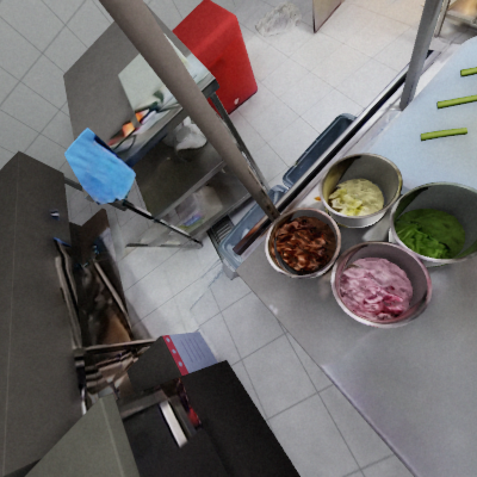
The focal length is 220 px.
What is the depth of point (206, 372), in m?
1.100
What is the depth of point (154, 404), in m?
0.767
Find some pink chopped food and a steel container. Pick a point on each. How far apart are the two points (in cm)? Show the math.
Pink chopped food: at (383, 283), depth: about 36.7 cm
Steel container: at (391, 177), depth: about 39.1 cm
Gap across the image: about 18.5 cm
Depth gap = 39.1 - 36.7 = 2.4 cm
Straight-line distance = sqrt(gap across the image^2 + depth gap^2) = sqrt(18.5^2 + 2.4^2) = 18.7 cm
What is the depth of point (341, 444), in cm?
100.2
